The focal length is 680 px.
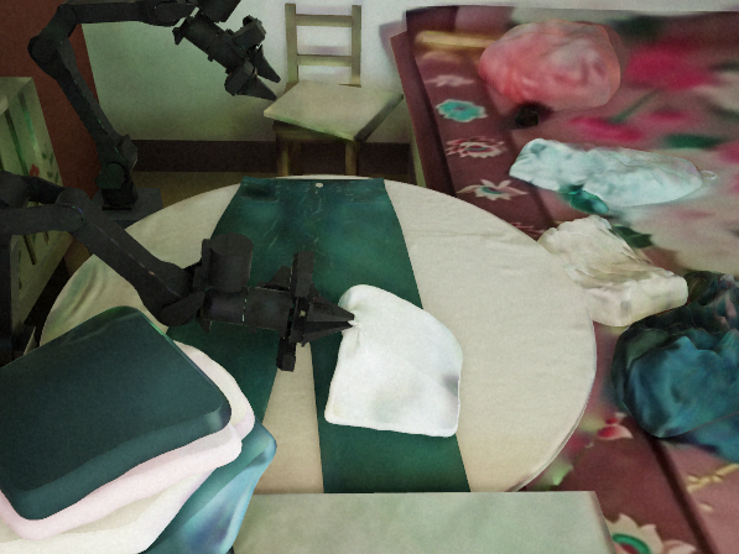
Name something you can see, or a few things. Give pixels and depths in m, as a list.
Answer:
- folded pale pink garment [214, 450]: 0.618 m
- pink plastic bag [562, 59]: 2.159 m
- light blue crumpled cloth [596, 170]: 1.770 m
- wooden chair [315, 115]: 2.538 m
- yellowish tan rod [443, 38]: 2.589 m
- folded dark green cloth [45, 404]: 0.602 m

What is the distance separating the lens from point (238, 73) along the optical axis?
1257 mm

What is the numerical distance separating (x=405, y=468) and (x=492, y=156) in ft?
3.687

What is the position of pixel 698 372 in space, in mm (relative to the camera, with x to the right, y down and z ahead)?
(519, 151, 1066)

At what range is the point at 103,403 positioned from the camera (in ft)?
1.968

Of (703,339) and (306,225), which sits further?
(306,225)

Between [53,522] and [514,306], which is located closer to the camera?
[53,522]

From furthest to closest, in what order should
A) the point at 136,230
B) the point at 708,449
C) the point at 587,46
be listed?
the point at 587,46 → the point at 136,230 → the point at 708,449

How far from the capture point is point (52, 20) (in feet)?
4.105

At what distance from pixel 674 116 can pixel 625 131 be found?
0.768ft

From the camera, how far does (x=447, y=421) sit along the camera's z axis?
0.994m

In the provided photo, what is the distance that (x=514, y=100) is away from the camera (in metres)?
2.180

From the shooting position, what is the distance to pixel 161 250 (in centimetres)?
137.7

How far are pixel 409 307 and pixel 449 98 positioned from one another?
1.277m

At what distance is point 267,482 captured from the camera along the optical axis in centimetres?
93.7

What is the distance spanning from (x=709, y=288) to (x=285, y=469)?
88.0cm

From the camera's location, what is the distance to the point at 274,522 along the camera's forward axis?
83.4 cm

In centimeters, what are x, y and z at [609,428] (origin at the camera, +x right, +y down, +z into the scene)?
(38.9, 24.5, 109.5)
